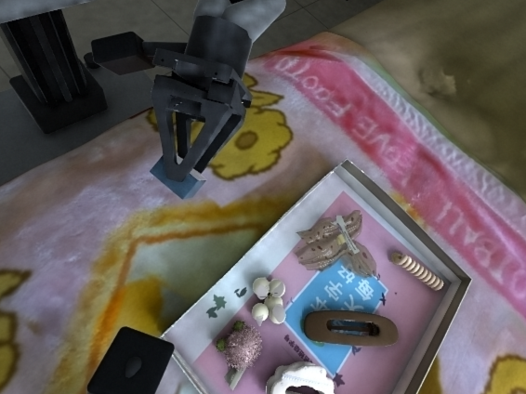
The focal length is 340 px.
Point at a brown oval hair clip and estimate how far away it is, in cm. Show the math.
Location: (319, 328)
Edges: (302, 325), (397, 330)
Apparent size = √((397 − 302)² + (330 − 325)²) = 95 px
Actual size ≈ 11.4 cm
Distance from the camera = focal length × actual size / apparent size = 340 × 11.4 / 95 = 40.8 cm
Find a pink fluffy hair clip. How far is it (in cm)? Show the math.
Location: (240, 353)
Edges: (218, 339), (250, 364)
Apparent size = √((250 − 218)² + (364 − 339)²) = 41 px
Actual size ≈ 4.1 cm
Distance from the camera = focal length × actual size / apparent size = 340 × 4.1 / 41 = 34.0 cm
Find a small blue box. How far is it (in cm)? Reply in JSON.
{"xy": [195, 178], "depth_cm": 30.0}
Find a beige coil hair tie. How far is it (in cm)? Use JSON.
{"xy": [408, 262], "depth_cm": 45.6}
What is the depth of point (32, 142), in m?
0.819
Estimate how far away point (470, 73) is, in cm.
77.2
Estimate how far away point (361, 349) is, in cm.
40.4
